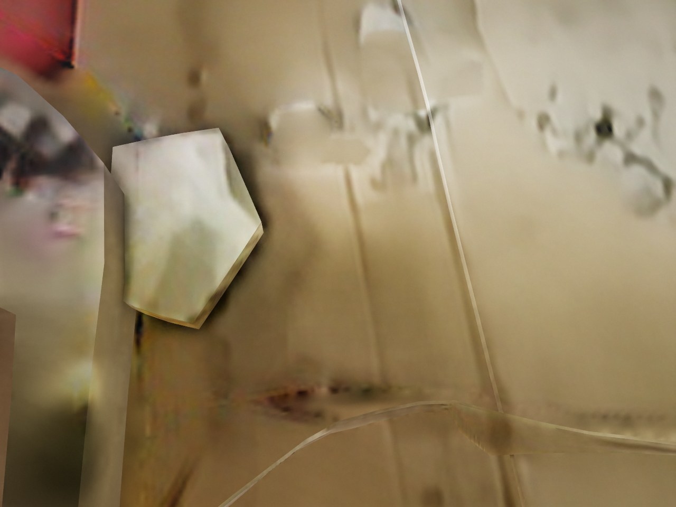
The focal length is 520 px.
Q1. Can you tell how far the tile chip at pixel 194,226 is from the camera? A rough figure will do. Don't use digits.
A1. Fourteen centimetres

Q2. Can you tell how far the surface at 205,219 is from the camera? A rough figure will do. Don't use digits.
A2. Fourteen centimetres

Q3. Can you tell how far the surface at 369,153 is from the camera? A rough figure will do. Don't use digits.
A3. Sixteen centimetres

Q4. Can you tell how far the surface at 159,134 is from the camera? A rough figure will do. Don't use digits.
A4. Fifteen centimetres

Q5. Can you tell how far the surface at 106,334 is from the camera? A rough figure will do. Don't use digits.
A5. Twelve centimetres

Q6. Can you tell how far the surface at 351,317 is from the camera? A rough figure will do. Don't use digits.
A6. Fourteen centimetres

